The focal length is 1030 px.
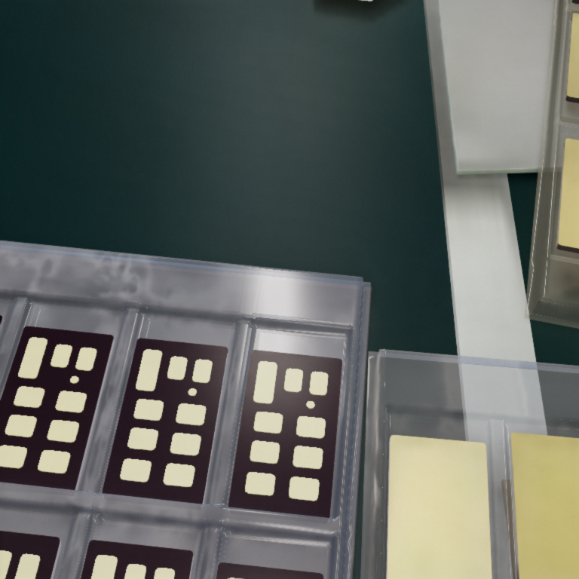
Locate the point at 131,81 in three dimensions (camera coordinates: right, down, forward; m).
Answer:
(-0.120, -0.158, 0.786)

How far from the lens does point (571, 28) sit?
32.20 inches

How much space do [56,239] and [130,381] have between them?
14.4 centimetres

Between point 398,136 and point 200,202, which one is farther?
point 398,136

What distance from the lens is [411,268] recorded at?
2.240ft

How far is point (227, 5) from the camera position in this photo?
0.847 metres

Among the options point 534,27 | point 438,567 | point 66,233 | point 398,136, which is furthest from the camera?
point 534,27

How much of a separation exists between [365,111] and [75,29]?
242 mm

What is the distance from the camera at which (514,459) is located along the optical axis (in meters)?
0.574

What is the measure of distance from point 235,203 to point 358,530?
0.827 feet

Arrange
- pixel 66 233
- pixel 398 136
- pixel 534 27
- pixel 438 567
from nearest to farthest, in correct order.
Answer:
pixel 438 567, pixel 66 233, pixel 398 136, pixel 534 27

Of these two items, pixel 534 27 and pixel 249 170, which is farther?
pixel 534 27

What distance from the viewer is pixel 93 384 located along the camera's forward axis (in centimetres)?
58.8

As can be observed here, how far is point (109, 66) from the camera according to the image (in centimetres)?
79.5

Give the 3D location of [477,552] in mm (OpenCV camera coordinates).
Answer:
(98, 137, 539)

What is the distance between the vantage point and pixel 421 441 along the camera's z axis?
57.9 cm

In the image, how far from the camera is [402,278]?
2.221 feet

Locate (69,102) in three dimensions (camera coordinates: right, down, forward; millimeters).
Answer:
(-163, -139, 768)

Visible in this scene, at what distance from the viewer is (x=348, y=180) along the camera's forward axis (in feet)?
2.395

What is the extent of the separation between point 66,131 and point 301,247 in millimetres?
200

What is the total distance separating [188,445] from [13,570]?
11.0 cm

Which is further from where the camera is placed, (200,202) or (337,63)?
(337,63)

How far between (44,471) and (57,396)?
0.154 feet
